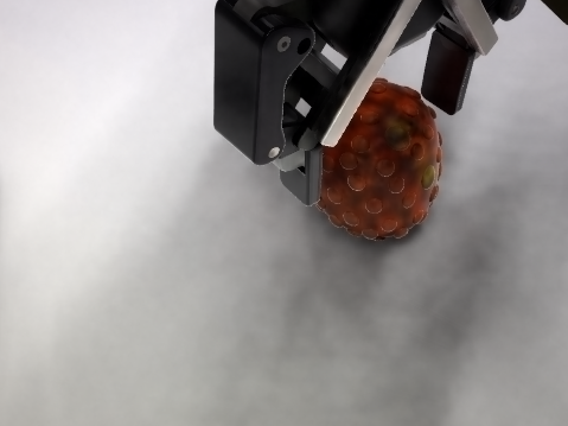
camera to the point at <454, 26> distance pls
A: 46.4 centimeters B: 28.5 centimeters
B
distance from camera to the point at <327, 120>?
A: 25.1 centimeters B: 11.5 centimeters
A
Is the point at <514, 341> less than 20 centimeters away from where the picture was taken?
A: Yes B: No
B
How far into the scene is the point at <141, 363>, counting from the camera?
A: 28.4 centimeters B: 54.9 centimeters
A
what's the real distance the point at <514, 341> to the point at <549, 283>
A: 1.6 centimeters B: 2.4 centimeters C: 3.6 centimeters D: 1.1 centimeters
C
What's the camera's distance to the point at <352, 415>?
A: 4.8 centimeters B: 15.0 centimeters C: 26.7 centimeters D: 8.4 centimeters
C
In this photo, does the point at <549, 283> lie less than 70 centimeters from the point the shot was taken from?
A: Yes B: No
A
